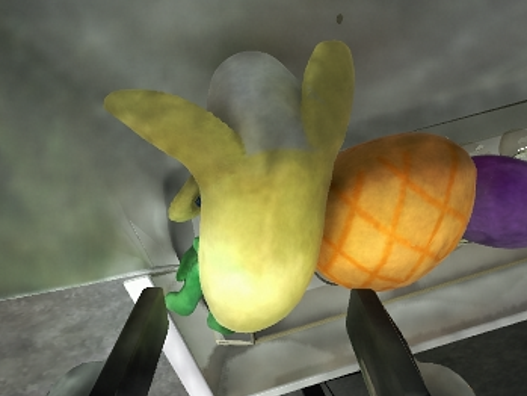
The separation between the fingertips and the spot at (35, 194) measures 92 millimetres.
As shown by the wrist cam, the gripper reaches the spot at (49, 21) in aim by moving up.
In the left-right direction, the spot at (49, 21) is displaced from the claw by 74 millimetres left.
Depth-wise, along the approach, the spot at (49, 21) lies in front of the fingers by 25 millimetres.
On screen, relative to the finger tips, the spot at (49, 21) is higher.
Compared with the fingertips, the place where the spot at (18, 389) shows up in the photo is lower.
